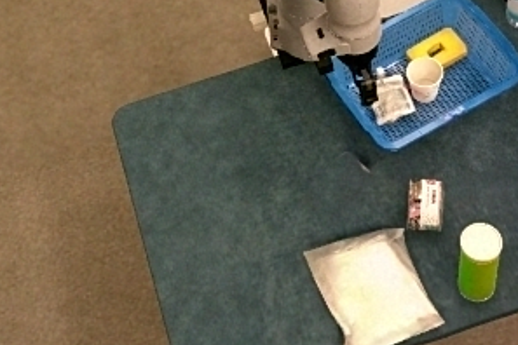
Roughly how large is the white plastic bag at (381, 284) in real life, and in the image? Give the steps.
Real size ≈ 17.6 cm
Edges: (328, 306), (414, 271)
Size in the image = sqrt((414 - 328)^2 + (306 - 271)^2) = 93 px
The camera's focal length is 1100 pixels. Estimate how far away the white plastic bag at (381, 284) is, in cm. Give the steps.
Distance from the camera = focal length * real size / size in the image = 1100 * 17.6 / 93 = 208.2 cm
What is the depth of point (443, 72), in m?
2.317
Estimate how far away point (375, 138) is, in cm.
216.0
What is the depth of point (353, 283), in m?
2.074
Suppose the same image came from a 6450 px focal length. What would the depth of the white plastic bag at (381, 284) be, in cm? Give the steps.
Distance from the camera = focal length * real size / size in the image = 6450 * 17.6 / 93 = 1220.6 cm
